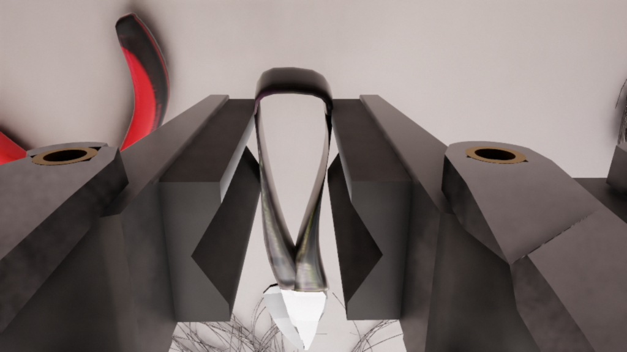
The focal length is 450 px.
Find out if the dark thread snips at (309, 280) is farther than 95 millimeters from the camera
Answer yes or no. Yes.
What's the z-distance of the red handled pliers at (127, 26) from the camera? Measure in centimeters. 13.7 centimeters from the camera.
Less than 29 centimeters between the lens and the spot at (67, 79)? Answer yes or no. Yes.
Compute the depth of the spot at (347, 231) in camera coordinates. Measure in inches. Close to 3.0 inches.
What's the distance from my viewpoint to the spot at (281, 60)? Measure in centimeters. It's 15.6 centimeters away.
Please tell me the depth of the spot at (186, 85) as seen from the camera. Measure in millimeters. Its depth is about 160 millimeters.
